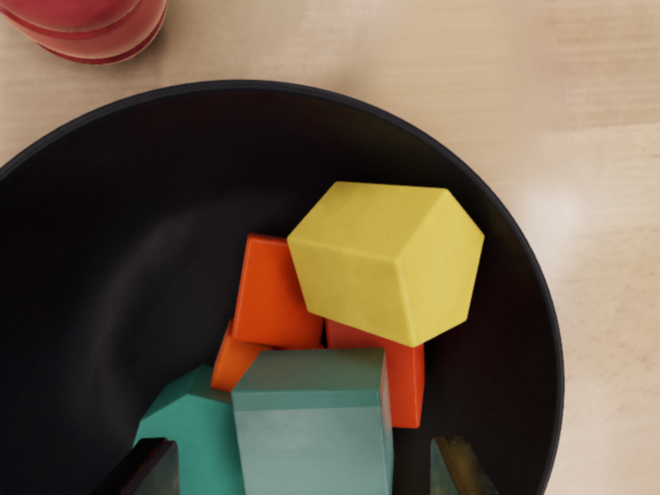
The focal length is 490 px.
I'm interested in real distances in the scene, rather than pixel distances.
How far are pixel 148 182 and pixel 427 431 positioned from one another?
0.430 ft

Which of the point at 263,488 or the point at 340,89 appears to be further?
the point at 340,89

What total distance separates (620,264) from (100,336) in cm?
20.9

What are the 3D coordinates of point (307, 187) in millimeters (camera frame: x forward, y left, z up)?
(171, 8, 21)

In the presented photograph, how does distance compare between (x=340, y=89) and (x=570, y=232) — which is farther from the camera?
(x=570, y=232)

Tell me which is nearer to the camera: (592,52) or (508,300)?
(508,300)

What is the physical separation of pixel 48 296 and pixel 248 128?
3.26 inches

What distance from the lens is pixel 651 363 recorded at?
21.8 centimetres

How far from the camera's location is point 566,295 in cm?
20.7

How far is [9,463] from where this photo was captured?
0.145 m

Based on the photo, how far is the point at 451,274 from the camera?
127 millimetres

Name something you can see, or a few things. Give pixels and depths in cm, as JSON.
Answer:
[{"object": "yellow block", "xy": [391, 284], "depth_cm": 11.5}]

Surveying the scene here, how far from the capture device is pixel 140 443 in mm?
106

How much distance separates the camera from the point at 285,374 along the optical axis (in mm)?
135

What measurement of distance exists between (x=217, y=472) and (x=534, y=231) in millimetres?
149

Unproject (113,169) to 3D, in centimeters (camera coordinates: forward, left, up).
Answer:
(13.9, 6.1, 2.2)

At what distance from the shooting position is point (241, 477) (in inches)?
5.90

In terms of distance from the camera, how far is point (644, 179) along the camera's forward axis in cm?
20.6
